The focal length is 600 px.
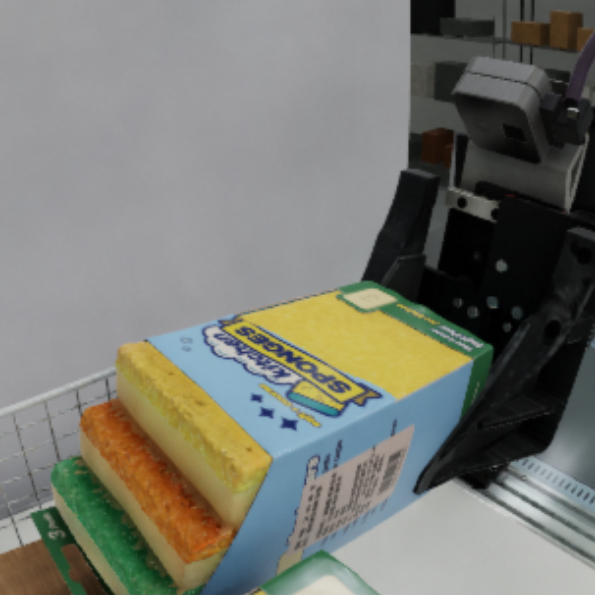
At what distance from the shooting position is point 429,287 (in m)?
0.308

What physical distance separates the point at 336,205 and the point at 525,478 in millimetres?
518

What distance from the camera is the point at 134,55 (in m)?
0.639

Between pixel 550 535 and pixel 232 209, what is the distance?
629 mm

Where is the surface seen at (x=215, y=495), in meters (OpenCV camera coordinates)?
(-0.021, 0.055, 0.159)

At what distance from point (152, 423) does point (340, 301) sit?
98mm

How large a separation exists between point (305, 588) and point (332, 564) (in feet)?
0.035

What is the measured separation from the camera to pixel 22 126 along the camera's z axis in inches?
22.83

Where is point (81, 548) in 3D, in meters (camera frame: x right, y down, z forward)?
(-0.070, 0.090, 0.189)

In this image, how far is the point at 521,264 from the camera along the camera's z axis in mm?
263

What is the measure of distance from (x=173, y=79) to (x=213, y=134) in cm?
9.7

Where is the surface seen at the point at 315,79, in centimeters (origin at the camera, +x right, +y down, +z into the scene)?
(3.3, -31.7, 84.9)

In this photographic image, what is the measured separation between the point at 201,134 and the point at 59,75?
0.211m

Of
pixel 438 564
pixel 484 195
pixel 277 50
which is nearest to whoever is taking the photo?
pixel 484 195

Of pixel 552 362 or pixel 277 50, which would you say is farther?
pixel 277 50

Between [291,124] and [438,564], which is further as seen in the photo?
[291,124]

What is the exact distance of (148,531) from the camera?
0.547 feet

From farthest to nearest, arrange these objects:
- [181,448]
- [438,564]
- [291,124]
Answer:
[291,124] > [438,564] > [181,448]

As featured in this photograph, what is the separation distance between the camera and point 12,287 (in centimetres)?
64.5

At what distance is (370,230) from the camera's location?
1070mm

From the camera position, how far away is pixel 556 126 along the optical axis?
0.236 metres

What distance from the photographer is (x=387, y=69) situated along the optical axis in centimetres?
95.4
